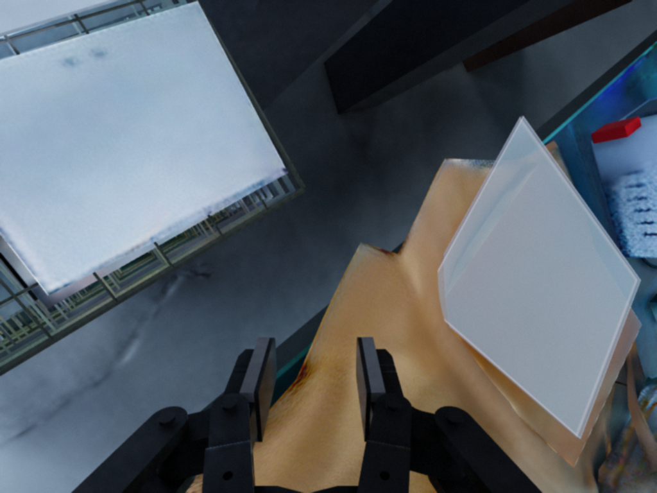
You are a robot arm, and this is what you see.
**Question:** In this image, which is closer: the translucent sheet at pixel (564,290) or the spot at pixel (496,477)?
1. the translucent sheet at pixel (564,290)
2. the spot at pixel (496,477)
**Answer:** 2. the spot at pixel (496,477)

**Question:** Give me the difference in range between the white sheet at pixel (79,176) and the spot at pixel (481,443), the first being farther.
1. 1.179m
2. 0.654m
3. 0.363m
4. 0.201m
**Answer:** 4. 0.201m

**Question:** Would the spot at pixel (376,330) be more than 0.089m from the camera in this shot?
1. Yes
2. No
**Answer:** 1. Yes

**Question:** Could you check which is nearer to the camera, the spot at pixel (259,100) or the spot at pixel (147,126)?
1. the spot at pixel (259,100)
2. the spot at pixel (147,126)
**Answer:** 2. the spot at pixel (147,126)

**Question:** What's the distance from my viewpoint to the spot at pixel (151,20)?
1. 0.626m
2. 0.334m
**Answer:** 2. 0.334m

**Question:** What is the depth value of the spot at pixel (614,438)?
1. 0.687m
2. 2.253m
3. 1.244m
4. 0.379m
**Answer:** 4. 0.379m

**Question:** Please determine how far apart the translucent sheet at pixel (564,290) and the spot at pixel (259,100) are.
1. 0.310m
2. 0.544m
**Answer:** 2. 0.544m

